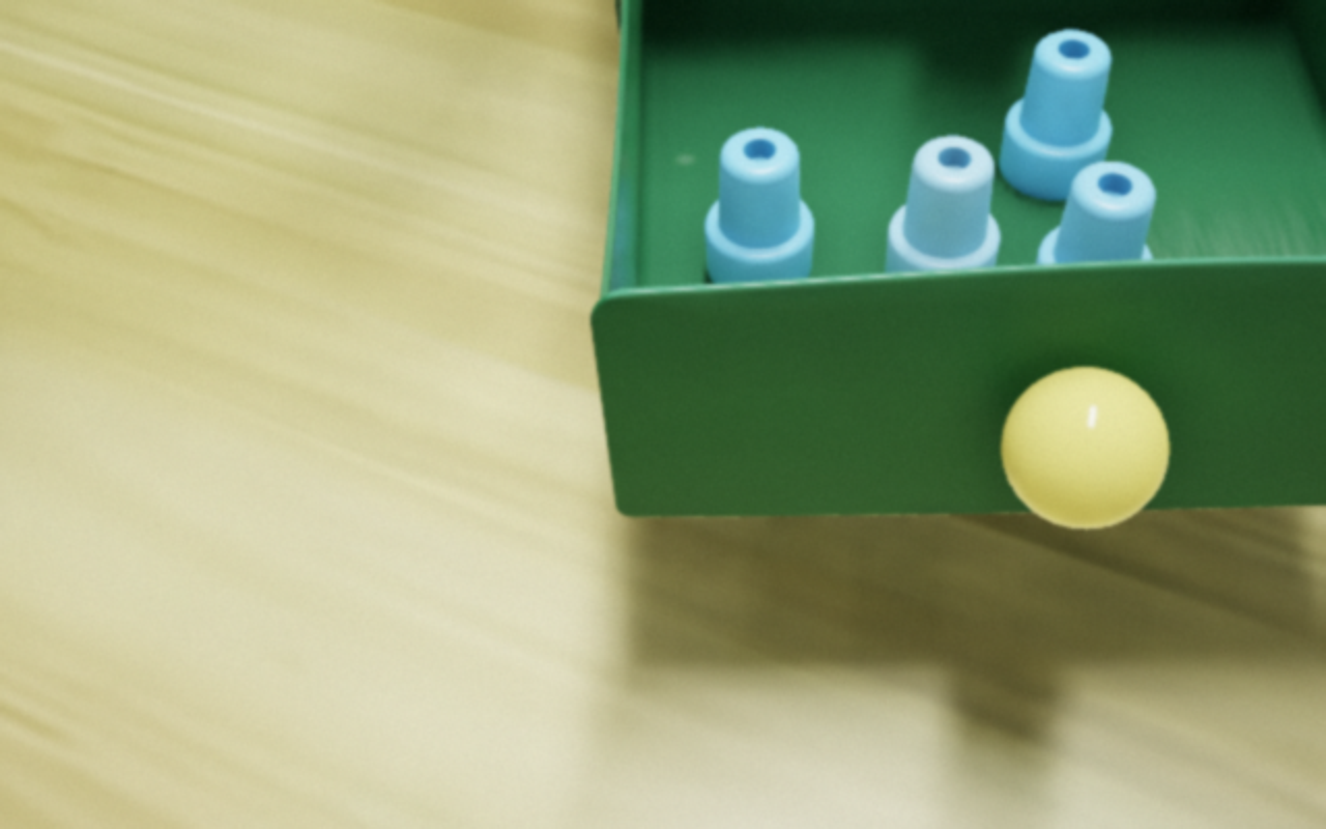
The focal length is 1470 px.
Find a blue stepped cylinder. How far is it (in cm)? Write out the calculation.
Position in the image: (1068, 63)
Opposite edges: (1046, 198), (1074, 31)
Size in the image = √((1074 - 1046)² + (198 - 31)²) = 169 px
Real size ≈ 4.2 cm
Distance = focal length · real size / size in the image = 1470 · 4.2 / 169 = 36.5 cm
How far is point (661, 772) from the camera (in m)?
0.38
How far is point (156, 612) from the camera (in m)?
0.41
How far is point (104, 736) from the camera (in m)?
0.39
